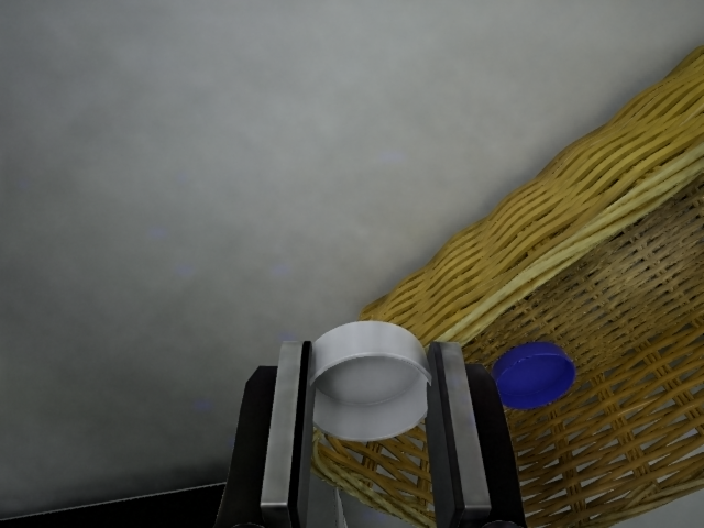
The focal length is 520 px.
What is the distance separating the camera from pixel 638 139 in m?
0.154

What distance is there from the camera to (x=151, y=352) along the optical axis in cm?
23.7

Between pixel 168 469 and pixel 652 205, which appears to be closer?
pixel 652 205

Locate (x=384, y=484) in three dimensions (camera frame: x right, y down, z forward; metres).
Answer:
(0.013, 0.091, 0.212)

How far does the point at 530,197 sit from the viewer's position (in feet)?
0.597

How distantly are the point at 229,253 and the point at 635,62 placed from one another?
0.540 ft

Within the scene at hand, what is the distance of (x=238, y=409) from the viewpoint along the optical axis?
266mm

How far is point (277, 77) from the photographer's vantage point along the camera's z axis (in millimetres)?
170

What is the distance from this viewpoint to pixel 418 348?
0.114 meters

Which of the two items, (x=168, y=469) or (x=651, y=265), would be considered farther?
(x=168, y=469)

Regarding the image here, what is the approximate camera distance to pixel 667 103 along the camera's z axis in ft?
0.522

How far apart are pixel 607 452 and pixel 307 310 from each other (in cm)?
16.3

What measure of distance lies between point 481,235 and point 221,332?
0.122 m

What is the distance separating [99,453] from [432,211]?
0.717 feet

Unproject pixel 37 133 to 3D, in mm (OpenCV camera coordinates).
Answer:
(-105, -44, 174)

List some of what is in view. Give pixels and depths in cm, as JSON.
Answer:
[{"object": "white cap", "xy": [352, 403], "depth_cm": 12.9}, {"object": "blue cap", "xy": [516, 382], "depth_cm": 26.2}, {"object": "wicker basket", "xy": [548, 227], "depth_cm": 15.6}]

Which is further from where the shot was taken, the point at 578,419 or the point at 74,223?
the point at 578,419

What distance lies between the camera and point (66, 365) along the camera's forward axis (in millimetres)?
237
